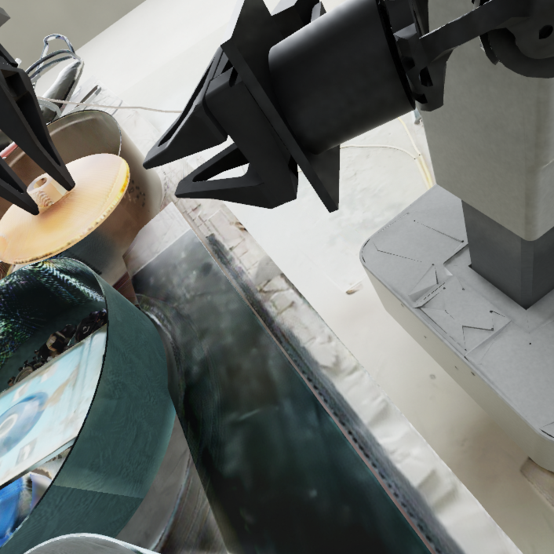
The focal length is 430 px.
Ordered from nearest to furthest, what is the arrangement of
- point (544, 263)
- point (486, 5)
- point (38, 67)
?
point (486, 5), point (544, 263), point (38, 67)

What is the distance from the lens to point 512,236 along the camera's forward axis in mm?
551

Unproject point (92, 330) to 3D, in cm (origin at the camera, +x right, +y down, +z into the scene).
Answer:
(-20.0, 5.9, 46.3)

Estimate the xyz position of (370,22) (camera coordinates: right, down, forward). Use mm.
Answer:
(39, -106, 188)

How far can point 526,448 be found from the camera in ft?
2.206

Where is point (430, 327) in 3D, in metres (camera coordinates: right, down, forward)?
(0.255, 0.085, 0.705)

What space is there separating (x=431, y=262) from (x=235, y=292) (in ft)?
1.622

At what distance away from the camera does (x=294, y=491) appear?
0.271 m

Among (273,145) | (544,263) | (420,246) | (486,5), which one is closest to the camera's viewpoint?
(486,5)

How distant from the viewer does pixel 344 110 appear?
206mm

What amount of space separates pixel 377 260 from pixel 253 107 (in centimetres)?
65.6

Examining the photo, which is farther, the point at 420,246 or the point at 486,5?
the point at 420,246

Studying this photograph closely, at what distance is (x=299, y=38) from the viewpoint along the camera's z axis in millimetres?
208

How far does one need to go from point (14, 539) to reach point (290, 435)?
0.599 feet

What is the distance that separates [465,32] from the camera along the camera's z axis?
0.163 m

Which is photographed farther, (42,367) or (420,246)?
(420,246)

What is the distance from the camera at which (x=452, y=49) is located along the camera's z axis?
0.560 ft

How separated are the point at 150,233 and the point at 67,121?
0.255 meters

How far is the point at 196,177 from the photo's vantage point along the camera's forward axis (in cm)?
28.7

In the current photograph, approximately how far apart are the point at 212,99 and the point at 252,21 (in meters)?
0.041

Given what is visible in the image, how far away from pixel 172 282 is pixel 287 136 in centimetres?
26.3

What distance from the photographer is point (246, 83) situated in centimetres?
19.8

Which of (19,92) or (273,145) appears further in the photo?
(19,92)
